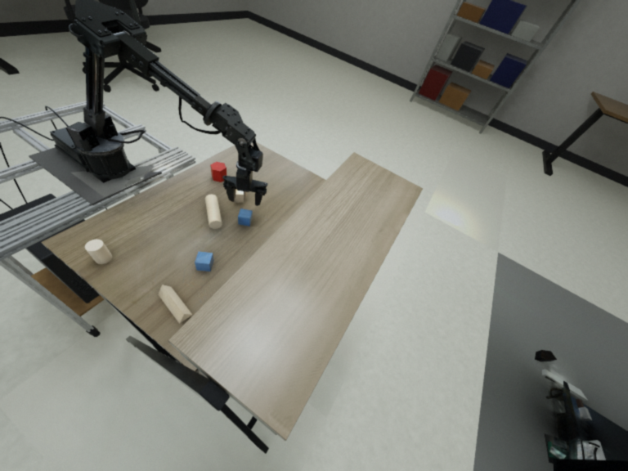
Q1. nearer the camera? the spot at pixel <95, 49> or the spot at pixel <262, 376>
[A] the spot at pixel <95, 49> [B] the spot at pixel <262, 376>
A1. B

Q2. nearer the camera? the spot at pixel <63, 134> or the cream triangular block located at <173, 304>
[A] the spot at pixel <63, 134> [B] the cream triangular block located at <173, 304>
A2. B

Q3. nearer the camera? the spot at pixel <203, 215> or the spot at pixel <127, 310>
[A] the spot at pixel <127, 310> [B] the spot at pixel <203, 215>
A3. A

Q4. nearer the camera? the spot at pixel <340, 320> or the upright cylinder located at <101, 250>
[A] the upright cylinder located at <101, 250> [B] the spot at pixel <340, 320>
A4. B

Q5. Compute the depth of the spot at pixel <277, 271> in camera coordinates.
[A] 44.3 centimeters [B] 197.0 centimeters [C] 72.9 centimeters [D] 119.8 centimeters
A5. A

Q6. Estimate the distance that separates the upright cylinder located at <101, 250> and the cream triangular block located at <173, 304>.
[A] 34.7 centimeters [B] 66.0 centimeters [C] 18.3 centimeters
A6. C

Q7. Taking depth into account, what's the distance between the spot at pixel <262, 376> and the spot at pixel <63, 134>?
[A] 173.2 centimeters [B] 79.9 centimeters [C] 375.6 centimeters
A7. B

